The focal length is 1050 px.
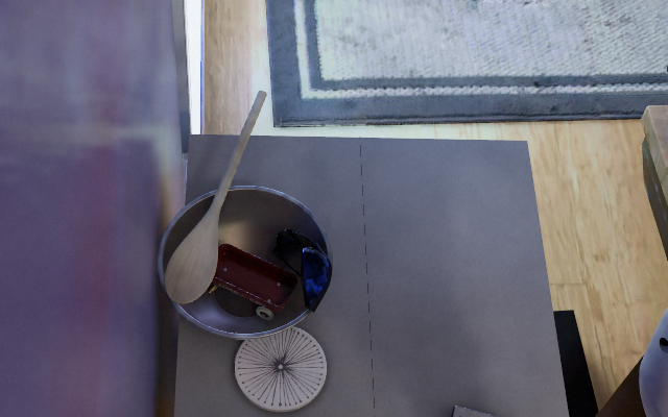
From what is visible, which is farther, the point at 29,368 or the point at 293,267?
the point at 293,267

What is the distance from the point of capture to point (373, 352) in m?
1.216

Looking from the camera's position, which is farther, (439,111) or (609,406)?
(439,111)

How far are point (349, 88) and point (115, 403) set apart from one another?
1.677m

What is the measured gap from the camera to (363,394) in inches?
46.76

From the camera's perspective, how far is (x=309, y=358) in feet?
3.931

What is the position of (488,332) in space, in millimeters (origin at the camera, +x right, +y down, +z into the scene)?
(183, 146, 1241)

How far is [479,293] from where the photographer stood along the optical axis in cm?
126.7

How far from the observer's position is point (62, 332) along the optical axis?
20.14 inches

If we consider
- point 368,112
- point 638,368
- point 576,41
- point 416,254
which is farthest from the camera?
point 576,41

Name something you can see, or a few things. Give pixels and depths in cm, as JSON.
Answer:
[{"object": "white round coaster", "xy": [292, 356], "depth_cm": 119.8}, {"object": "wooden spoon", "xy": [192, 254], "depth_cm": 117.5}, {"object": "red container", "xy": [240, 274], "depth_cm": 122.2}]

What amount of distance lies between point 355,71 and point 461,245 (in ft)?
3.793

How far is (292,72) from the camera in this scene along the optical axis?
2379 millimetres

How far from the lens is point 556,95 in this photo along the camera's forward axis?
2.403 metres

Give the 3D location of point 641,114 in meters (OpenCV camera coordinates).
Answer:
(0.699, -0.215, 2.393)

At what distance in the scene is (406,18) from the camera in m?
2.491

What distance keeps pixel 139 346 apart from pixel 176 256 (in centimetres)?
22.0

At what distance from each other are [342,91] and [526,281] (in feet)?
3.797
